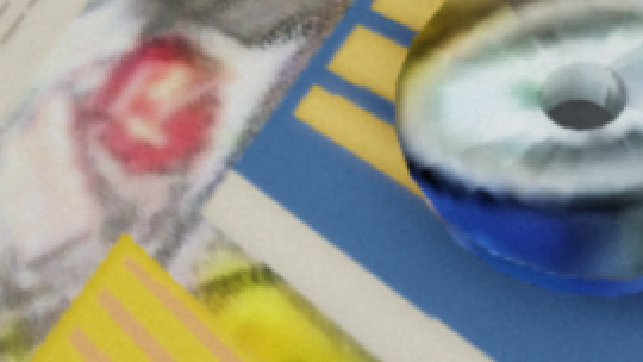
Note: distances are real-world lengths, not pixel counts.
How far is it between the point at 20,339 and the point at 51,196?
0.024 metres

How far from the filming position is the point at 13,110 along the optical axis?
120mm

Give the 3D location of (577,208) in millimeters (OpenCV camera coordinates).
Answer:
(25, 2, 75)

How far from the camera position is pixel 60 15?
0.405ft

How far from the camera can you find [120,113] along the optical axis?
0.113 metres

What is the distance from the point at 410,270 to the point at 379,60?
3.0cm

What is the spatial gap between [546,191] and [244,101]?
1.89 inches

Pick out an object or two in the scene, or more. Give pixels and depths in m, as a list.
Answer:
- shiny disc (579,134): 0.076 m

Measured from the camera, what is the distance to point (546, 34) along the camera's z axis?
0.080 meters

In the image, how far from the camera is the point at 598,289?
8.4cm

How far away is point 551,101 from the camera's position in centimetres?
8.7

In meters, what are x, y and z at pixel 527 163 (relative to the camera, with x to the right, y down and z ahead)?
(0.021, -0.002, 0.077)

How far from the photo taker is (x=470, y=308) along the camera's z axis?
8.9 cm

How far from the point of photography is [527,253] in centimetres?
7.5

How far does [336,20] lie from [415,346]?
4.8cm
